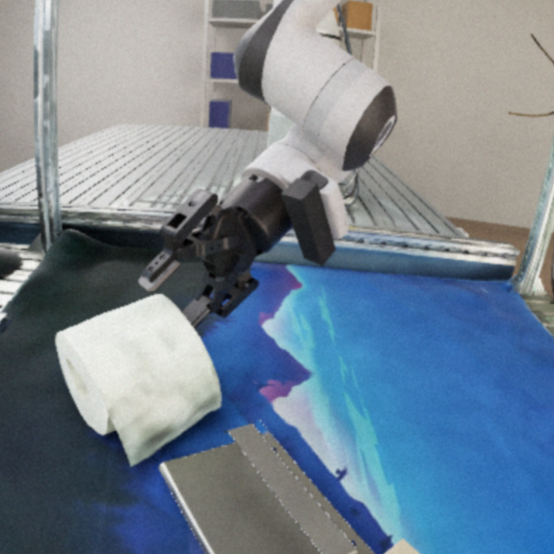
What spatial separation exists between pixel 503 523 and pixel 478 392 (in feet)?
0.61

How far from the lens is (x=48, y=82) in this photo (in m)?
0.58

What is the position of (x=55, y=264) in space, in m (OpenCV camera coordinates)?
(-0.343, -0.018, 0.631)

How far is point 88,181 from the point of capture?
88.1cm

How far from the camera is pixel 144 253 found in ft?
2.37

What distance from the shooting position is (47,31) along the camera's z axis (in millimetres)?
547

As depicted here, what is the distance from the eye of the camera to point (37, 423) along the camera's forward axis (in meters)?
0.36

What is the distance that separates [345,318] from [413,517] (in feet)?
1.05

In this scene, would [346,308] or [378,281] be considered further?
[378,281]

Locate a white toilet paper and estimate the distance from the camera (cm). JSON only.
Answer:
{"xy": [142, 362], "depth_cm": 35.6}

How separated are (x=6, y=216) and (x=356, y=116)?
25.78 inches

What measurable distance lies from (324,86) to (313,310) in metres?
0.32

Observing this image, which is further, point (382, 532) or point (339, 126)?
point (339, 126)

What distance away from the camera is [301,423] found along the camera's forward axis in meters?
0.42

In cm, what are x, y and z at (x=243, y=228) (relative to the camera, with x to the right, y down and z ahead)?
(-3.4, -5.0, 44.9)

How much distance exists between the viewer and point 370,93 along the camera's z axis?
390 mm

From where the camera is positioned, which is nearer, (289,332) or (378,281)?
(289,332)

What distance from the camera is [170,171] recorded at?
3.291ft
